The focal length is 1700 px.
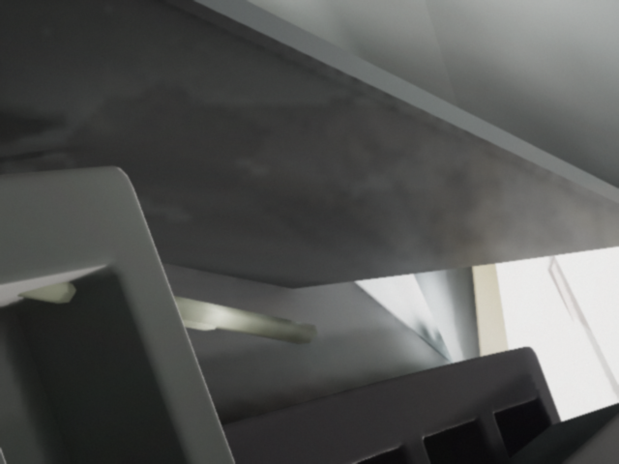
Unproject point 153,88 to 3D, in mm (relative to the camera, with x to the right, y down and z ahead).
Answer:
(-32, -29, 347)

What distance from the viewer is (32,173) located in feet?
1.07

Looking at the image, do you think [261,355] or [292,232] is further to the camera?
[261,355]

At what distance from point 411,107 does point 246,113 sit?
3.8cm

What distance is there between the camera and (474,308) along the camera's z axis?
76.8 cm

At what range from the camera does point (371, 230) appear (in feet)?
1.70

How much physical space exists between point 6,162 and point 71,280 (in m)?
0.05

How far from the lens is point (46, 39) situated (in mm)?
309

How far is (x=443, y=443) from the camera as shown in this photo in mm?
614

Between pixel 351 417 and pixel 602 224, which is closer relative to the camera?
pixel 351 417

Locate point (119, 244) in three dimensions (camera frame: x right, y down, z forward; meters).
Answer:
(-0.039, 0.002, 0.345)

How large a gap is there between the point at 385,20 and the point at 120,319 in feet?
1.05

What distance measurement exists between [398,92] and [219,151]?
0.05 meters

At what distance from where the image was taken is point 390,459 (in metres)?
0.54

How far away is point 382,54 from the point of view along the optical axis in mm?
634

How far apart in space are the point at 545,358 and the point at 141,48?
18.59 inches

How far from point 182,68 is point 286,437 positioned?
15.8 cm

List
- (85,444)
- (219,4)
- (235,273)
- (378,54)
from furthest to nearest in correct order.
(378,54)
(235,273)
(85,444)
(219,4)

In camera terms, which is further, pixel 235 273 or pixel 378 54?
pixel 378 54

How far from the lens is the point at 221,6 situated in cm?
30.3

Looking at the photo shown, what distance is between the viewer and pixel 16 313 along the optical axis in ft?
1.15

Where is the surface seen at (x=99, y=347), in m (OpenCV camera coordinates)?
(-0.043, 0.024, 0.345)

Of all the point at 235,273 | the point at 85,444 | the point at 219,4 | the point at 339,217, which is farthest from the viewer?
the point at 235,273
